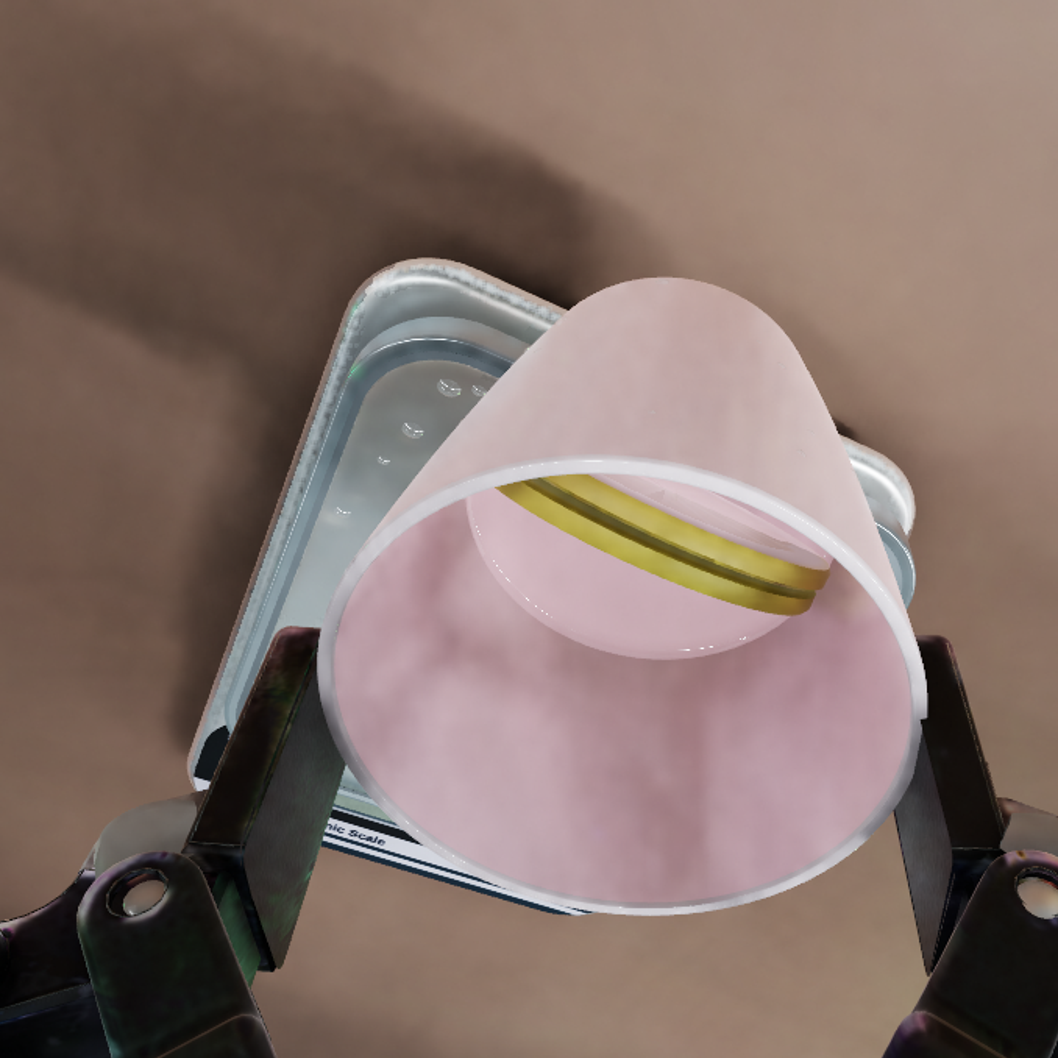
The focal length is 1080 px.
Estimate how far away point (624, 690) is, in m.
0.185
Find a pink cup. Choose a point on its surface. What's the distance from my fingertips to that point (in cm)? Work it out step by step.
Where the fingertips would meet: at (628, 642), depth ≈ 15.9 cm
Pink cup: at (685, 742), depth ≈ 17.6 cm
Forward = object depth - fingertip depth = 17.6 - 15.9 = 1.7 cm
Right of the fingertips ≈ 0.9 cm
Down from the fingertips ≈ 1.8 cm
Total distance = sqrt(forward^2 + right^2 + down^2) = sqrt(1.7^2 + 0.9^2 + 1.8^2) = 2.6 cm
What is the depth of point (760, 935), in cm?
40.5
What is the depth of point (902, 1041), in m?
0.091
